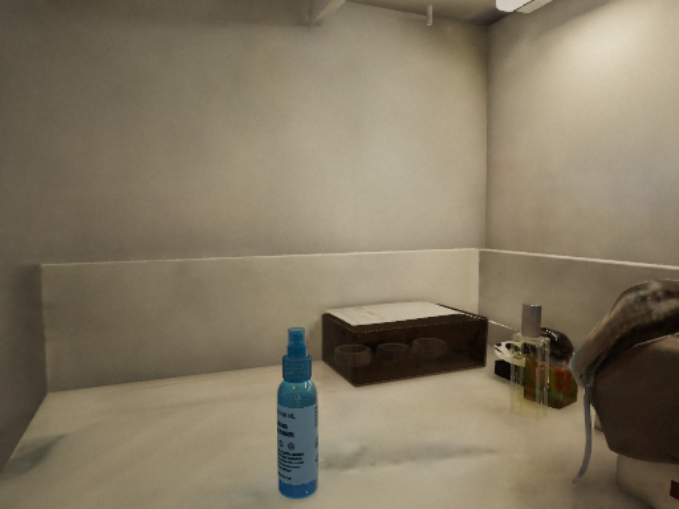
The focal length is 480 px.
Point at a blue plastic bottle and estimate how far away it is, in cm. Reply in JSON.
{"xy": [301, 400], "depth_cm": 35.0}
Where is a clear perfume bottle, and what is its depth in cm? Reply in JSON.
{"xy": [531, 404], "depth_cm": 49.5}
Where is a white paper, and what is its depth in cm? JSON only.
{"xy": [402, 309], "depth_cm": 68.9}
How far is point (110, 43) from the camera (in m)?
0.592
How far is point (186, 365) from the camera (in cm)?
63.6
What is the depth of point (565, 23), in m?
0.647
